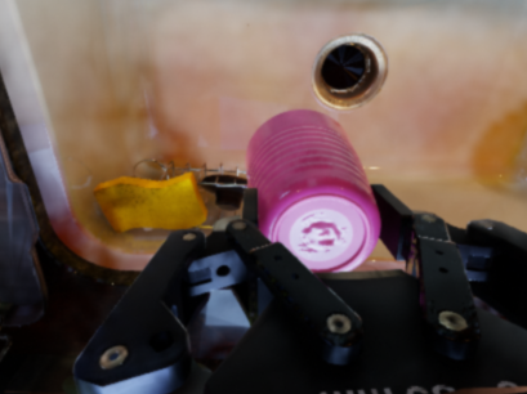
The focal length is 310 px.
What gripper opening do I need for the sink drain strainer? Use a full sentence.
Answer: The real width of the sink drain strainer is roughly 4.5 inches.
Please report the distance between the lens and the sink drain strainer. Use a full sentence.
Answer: Looking through the camera, the sink drain strainer is about 20.7 inches away.
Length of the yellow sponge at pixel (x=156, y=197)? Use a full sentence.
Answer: Along its longest axis, the yellow sponge at pixel (x=156, y=197) measures 4.7 inches.
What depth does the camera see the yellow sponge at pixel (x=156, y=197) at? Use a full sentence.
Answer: The range from the camera to the yellow sponge at pixel (x=156, y=197) is 14.3 inches.
